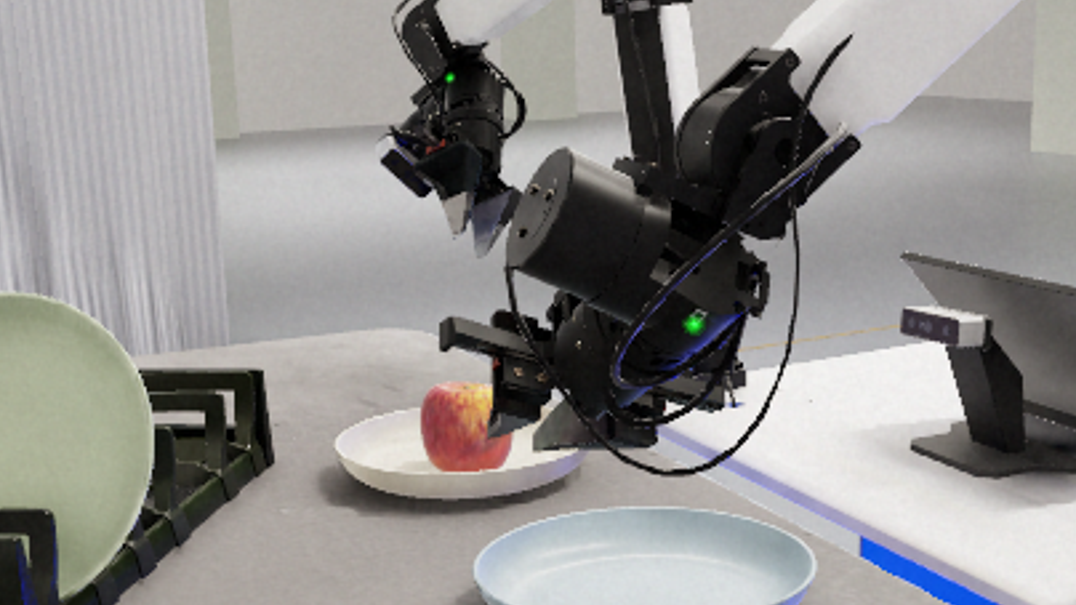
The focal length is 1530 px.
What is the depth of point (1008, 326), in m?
1.165
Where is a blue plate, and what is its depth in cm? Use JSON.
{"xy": [584, 587], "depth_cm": 91.1}
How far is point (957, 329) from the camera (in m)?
1.092
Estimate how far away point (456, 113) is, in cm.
144.0
